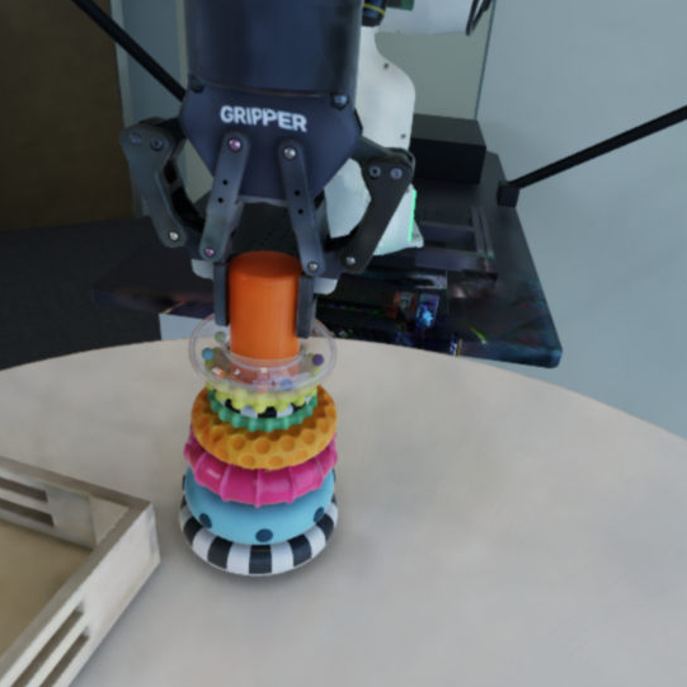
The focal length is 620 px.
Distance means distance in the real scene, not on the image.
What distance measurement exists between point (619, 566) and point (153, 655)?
0.301 m

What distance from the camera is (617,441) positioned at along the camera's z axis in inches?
21.02

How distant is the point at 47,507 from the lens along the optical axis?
1.259ft

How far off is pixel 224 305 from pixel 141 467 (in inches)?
7.77

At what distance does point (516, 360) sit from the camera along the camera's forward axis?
2.572 feet

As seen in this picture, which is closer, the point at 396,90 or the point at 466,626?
the point at 466,626

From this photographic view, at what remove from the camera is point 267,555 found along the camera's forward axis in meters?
0.372

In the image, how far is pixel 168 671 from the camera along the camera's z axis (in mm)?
328

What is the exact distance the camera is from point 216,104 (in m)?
0.280

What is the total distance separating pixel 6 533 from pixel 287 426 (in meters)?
0.206

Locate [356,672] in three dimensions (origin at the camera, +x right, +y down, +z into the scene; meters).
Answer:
(0.007, 0.181, 0.334)

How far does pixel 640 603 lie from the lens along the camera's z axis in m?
0.387

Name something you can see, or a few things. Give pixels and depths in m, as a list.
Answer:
- clear ring (252, 382): 0.316 m
- orange ring (310, 431): 0.354 m
- green ring (224, 414): 0.349 m

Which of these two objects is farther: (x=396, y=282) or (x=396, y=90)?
(x=396, y=282)

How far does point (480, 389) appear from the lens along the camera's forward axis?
591mm

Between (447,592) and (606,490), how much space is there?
0.567 feet

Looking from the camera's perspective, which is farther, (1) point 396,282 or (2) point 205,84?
(1) point 396,282

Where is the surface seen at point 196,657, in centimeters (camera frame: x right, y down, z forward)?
(-8.1, 17.3, 33.6)
